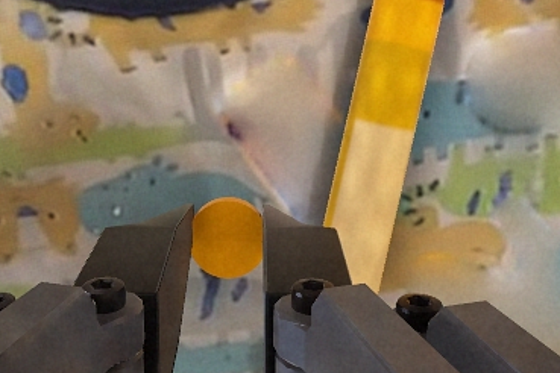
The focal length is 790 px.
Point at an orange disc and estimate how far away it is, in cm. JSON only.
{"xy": [214, 237], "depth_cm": 16.4}
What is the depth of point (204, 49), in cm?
19.8
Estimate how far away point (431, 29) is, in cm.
18.5
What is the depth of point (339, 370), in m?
0.084
